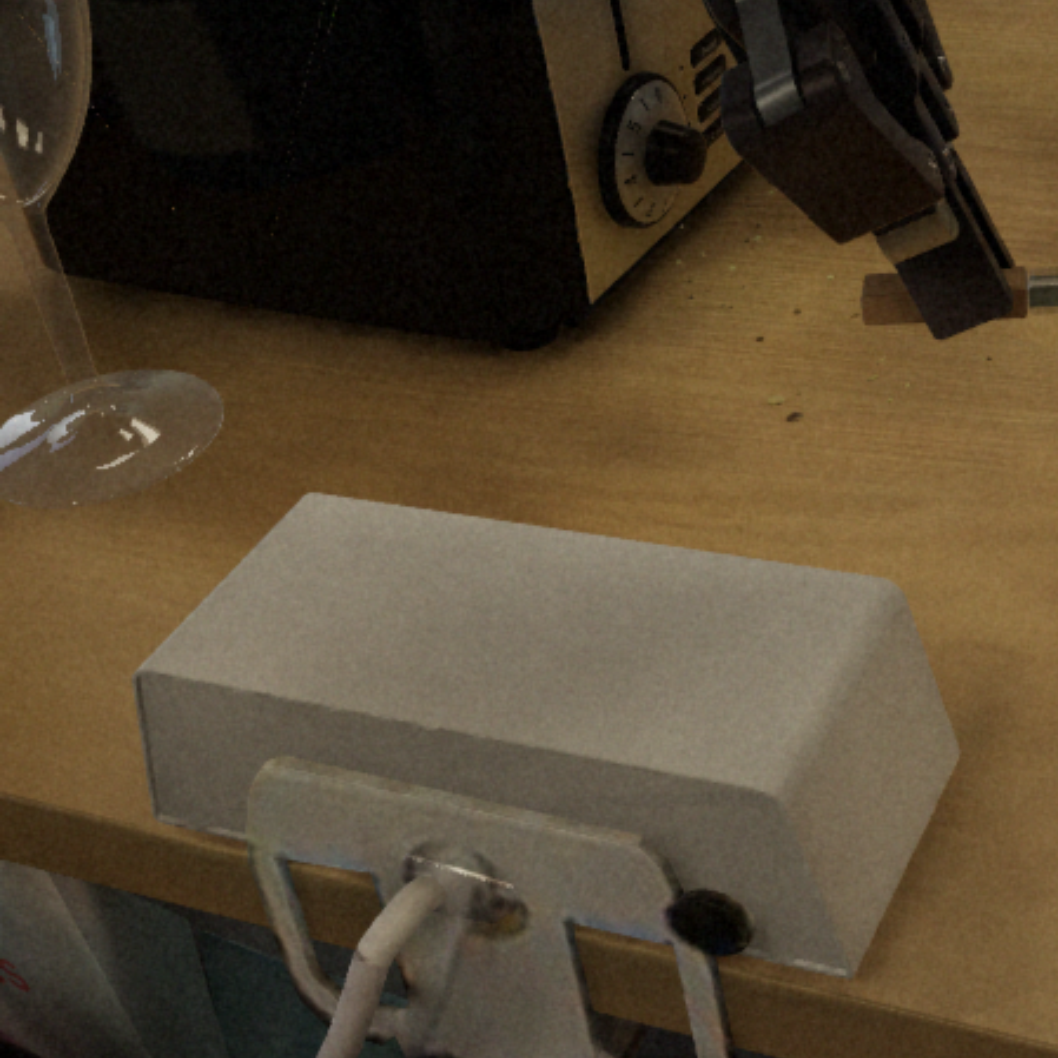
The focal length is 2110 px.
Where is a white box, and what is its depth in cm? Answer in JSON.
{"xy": [755, 771], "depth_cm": 44.0}
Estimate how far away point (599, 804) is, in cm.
46.1
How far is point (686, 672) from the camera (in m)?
0.469
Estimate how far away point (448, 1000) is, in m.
0.517
